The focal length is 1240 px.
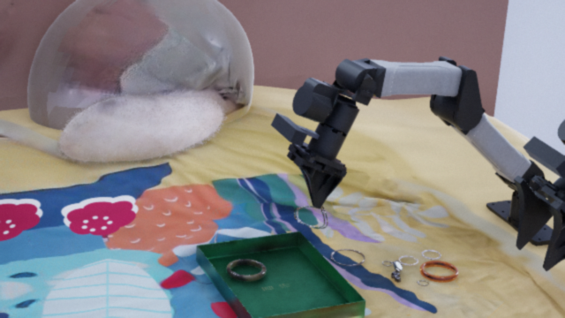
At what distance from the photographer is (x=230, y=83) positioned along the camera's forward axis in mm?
2693

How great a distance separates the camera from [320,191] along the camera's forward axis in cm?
231.7

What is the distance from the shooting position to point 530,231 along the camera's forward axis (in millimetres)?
2020

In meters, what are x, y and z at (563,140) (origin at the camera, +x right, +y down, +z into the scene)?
(0.436, -0.029, 1.917)

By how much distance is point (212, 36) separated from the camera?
2.643m

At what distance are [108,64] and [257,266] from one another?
0.564 metres

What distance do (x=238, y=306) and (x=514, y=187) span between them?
70.4cm

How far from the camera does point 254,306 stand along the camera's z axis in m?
2.229

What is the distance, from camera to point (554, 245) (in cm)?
194.1

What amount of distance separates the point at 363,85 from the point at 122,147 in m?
0.572

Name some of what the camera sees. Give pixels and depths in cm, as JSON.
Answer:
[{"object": "reddish-brown bangle", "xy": [438, 278], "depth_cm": 235.4}, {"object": "dark brown bangle", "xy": [229, 274], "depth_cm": 232.4}]

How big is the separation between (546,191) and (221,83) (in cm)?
94.4

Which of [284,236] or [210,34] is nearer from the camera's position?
[284,236]

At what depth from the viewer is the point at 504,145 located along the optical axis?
248.5 centimetres

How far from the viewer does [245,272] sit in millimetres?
2350

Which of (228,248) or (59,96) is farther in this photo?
(59,96)

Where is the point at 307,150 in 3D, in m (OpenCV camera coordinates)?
(0.046, -0.015, 2.264)

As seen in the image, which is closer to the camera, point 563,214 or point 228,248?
point 563,214
